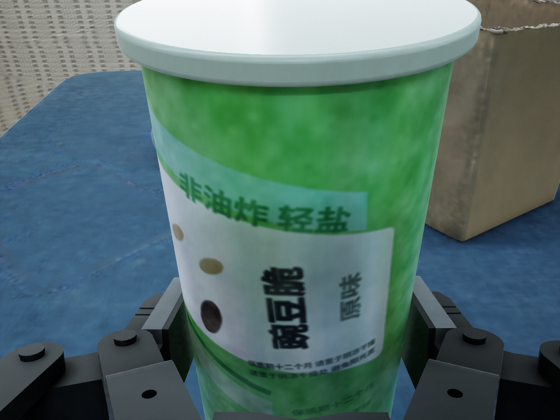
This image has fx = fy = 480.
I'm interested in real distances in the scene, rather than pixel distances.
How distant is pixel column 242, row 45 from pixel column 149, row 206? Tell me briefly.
Roughly 37.3 cm in a straight line.

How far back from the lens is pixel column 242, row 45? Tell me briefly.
7.3 cm or so.

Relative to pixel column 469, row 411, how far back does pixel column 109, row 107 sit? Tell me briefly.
Estimated 57.9 cm.

